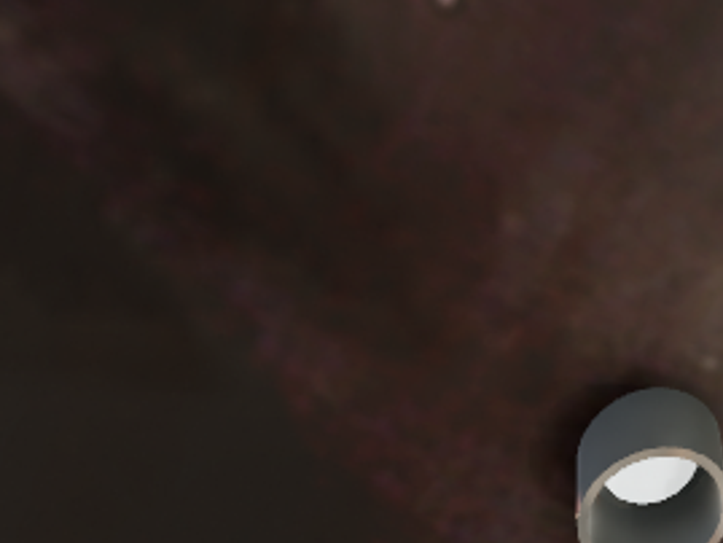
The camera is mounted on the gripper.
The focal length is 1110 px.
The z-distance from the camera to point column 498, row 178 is 0.158 meters.
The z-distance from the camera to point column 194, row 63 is 0.153 meters.
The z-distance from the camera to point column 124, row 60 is 0.153 meters.
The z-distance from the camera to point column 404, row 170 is 0.158 meters.
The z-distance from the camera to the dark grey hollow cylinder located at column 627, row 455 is 0.155 meters.
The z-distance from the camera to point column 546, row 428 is 0.172 meters.
